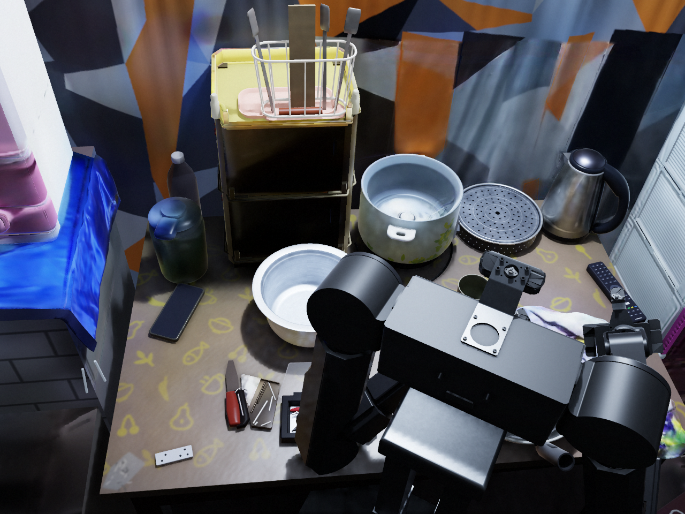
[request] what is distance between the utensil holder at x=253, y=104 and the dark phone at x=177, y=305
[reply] About 0.51 metres apart.
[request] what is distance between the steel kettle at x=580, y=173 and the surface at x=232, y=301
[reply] About 0.92 metres apart.
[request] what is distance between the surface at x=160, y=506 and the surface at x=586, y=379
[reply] About 0.91 metres apart.
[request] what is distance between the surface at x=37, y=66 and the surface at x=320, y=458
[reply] About 0.96 metres apart.
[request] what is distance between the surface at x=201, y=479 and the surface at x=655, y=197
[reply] About 1.44 metres apart.
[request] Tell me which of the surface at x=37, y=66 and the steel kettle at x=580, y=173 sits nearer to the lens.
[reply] The surface at x=37, y=66, I think.
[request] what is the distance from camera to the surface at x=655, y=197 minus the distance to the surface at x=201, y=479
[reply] By about 0.58 metres.
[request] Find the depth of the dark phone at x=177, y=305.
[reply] 1.55 metres from the camera.
